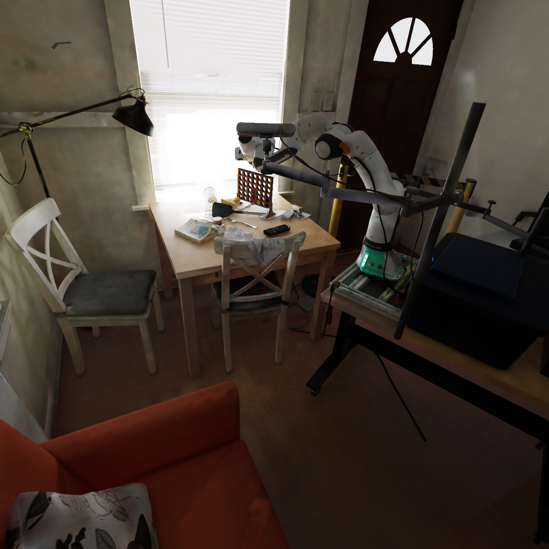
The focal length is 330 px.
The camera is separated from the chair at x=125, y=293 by 1.76 m.
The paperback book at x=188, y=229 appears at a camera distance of 1.82 m.
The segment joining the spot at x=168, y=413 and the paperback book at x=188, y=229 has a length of 1.06 m.
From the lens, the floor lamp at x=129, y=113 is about 1.64 m away.
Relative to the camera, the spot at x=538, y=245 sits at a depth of 2.10 m.
